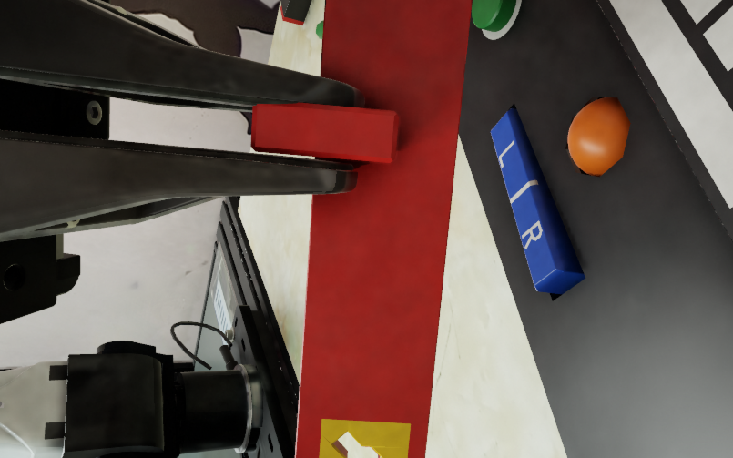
[request] Distance of the trackball at (601,147) from the lens? No need to be exact. Answer in a sentence.
[reply] The depth is 15 cm.
[request] Give the depth of the surface at (637,274) relative to the camera. No need to be exact. Tell me briefly.
[reply] Around 14 cm.
[request] Let me know the depth of the red rectangular panel at (395,261). No need to be exact. Answer in a sentence.
[reply] It's roughly 14 cm from the lens.
